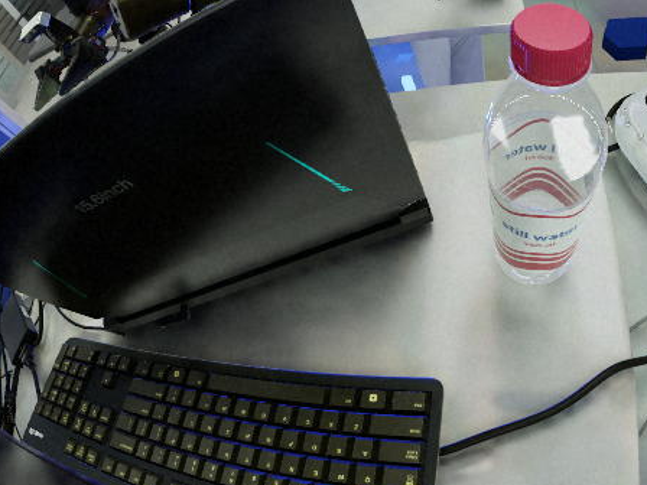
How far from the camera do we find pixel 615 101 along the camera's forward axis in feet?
1.290

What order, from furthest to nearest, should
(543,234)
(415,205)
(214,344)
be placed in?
(214,344)
(415,205)
(543,234)

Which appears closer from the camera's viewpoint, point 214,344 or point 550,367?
point 550,367

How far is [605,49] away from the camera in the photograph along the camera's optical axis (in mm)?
1226

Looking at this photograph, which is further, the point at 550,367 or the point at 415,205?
the point at 415,205

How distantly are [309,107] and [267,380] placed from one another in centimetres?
22.9

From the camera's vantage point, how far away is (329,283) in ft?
1.250

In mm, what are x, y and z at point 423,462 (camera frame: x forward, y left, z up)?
(264, -61, -149)

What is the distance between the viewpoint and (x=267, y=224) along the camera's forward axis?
1.041 ft

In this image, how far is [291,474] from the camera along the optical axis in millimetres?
285

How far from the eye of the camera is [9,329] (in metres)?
0.519

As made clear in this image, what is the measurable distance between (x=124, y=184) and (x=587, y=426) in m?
0.347

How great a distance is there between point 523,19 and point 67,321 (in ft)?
1.918

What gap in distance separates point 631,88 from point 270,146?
1.399 ft

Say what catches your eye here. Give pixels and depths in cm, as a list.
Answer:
- power supply (10, 326): 51.9 cm
- black laptop (189, 195): 26.7 cm
- clear water bottle (568, 137): 15.6 cm

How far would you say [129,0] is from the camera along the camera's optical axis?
0.905ft

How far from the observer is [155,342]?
433 mm

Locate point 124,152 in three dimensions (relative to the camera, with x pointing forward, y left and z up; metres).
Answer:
(0.221, 0.110, 0.047)
